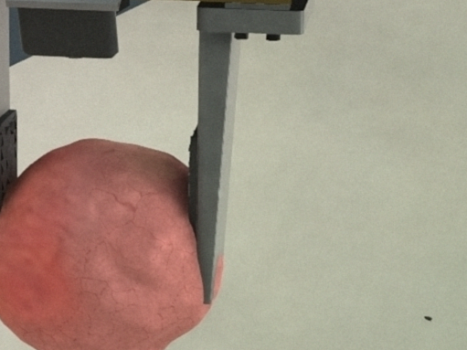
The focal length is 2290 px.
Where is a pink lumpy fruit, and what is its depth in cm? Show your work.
Pixel: (116, 240)
Edge pixels: (30, 164), (172, 341)
Size in the image = √((172 - 30)² + (341 - 164)²) = 227 px
True size ≈ 6.0 cm
Depth = focal length × true size / size in the image = 2290 × 6.0 / 227 = 60.5 cm
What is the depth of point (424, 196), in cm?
73.3
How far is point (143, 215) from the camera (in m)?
0.589
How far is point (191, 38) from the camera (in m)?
0.815
